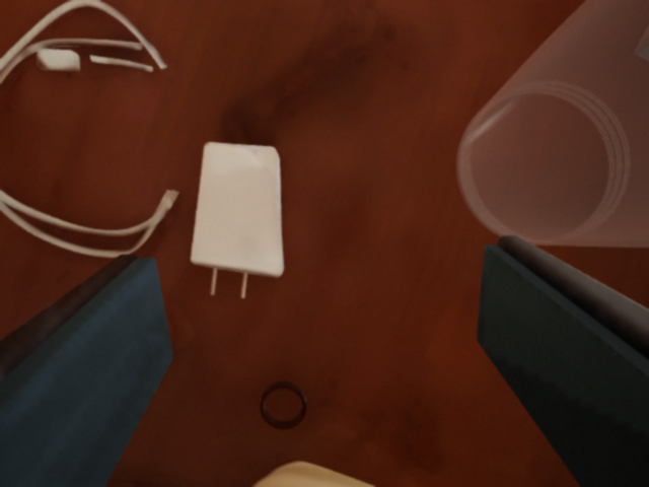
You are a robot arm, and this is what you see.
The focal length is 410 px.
Measure the white wall charger @ (248, 177) to the dark reddish-brown ring @ (277, 386), straight line. I need it in centimetres. Format: JSON
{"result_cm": 9.4}
The white charging cable @ (85, 2) is how far from point (527, 409) (centimetres)? Format: JSON
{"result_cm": 23.7}
Quick one: depth of the dark reddish-brown ring @ (277, 386) (centimetres)? Format: JSON
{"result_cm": 18.7}
Check whether point (527, 409) lies at a greater depth than the white wall charger @ (248, 177). Format: JSON
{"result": false}
Give me the range from the camera to point (529, 279). I need it in centimetres. Format: JSON
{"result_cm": 6.1}
Is point (77, 423) at a shallower depth than the white charging cable @ (85, 2)? Format: JSON
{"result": true}
Range to point (158, 214) (centimetres)? Format: JSON
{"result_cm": 18.7}
